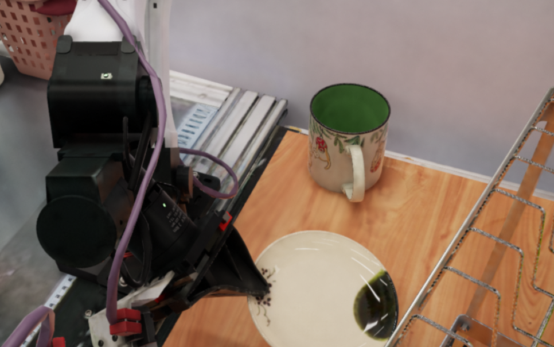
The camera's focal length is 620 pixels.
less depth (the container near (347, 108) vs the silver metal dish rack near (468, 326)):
the silver metal dish rack
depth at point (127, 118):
48.3cm
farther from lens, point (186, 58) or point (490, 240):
point (186, 58)
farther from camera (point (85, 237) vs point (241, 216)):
point (241, 216)
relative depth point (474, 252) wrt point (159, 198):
24.0cm
